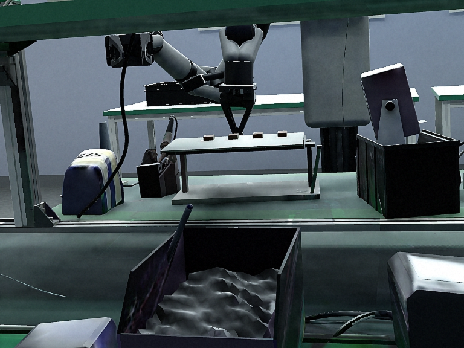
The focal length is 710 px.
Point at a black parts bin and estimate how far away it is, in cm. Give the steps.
Location: (380, 173)
Endpoints: (406, 143), (412, 216)
Size in pixels = sqrt((412 - 406)^2 + (216 - 143)^2) = 73 px
Actual size ≈ 12.5 cm
Distance = focal length * actual size / size in pixels = 710 * 12.5 / 73 = 121.6 cm
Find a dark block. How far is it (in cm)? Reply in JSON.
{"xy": [154, 183], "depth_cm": 148.6}
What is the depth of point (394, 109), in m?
1.380
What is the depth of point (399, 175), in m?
1.176
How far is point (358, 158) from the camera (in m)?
1.354
